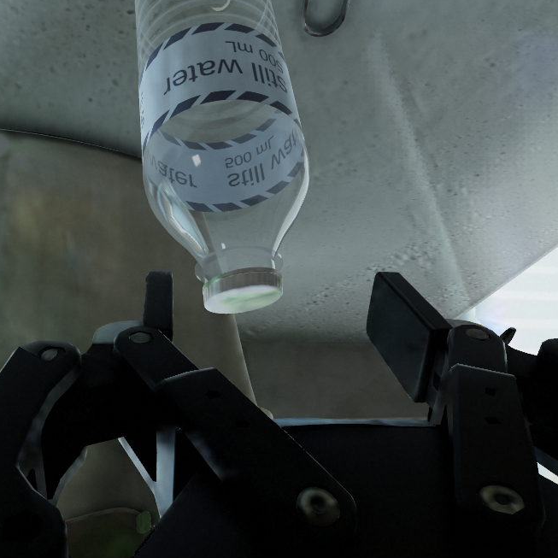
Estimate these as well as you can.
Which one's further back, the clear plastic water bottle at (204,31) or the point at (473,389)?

I'd go with the clear plastic water bottle at (204,31).

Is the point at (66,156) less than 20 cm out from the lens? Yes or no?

no

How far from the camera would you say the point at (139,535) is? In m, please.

About 0.427 m.

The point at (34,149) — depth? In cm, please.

Its depth is about 34.8 cm.

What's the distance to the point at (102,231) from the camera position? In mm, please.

Its depth is about 339 mm.

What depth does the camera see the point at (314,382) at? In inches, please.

29.1 in or so.

